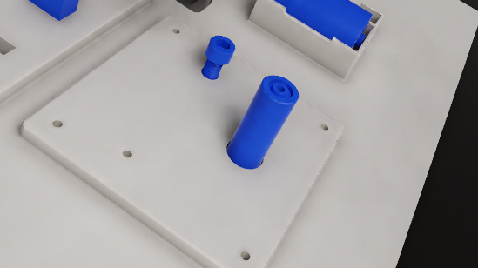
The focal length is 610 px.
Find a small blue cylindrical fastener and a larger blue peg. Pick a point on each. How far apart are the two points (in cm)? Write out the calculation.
Small blue cylindrical fastener: at (219, 45), depth ≈ 29.4 cm
Larger blue peg: at (282, 98), depth ≈ 24.0 cm
Difference in the image plane ≈ 3.5 cm
Depth difference = 29.4 − 24.0 = 5.4 cm
Distance = √(difference in the image plane² + depth difference²) = √(3.5² + 5.4²) = 6.4 cm
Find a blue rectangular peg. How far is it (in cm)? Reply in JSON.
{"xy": [61, 0], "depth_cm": 28.1}
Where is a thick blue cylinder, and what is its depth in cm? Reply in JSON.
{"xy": [315, 1], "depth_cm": 34.3}
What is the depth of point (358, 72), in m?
0.359
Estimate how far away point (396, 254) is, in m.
0.267
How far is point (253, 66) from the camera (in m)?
0.329
